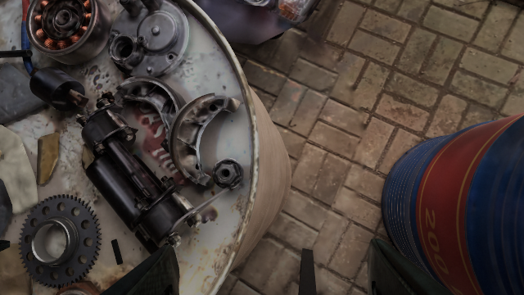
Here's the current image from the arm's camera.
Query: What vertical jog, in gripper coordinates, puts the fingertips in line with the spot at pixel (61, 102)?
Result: Down: 3.6 cm
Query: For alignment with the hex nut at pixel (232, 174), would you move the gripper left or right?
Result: Left
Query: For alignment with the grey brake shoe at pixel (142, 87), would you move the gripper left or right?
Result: Left
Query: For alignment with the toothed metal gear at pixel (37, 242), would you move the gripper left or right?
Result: Left
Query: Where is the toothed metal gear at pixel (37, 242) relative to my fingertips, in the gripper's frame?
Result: Left: 30.0 cm; down: 20.1 cm; forward: 20.7 cm
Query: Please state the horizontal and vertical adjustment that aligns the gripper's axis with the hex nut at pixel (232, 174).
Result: Left: 4.1 cm; down: 9.7 cm
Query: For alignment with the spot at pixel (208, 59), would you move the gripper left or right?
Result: Left
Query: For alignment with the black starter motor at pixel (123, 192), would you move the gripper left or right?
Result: Left
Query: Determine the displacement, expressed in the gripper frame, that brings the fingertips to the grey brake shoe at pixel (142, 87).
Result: Left: 16.6 cm; down: 1.9 cm; forward: 30.0 cm
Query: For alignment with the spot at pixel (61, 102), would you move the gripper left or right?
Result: Left
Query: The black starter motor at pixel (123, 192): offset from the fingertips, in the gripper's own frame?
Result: Left: 16.9 cm; down: 11.8 cm; forward: 20.5 cm
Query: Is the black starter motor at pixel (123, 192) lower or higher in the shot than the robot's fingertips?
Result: Higher
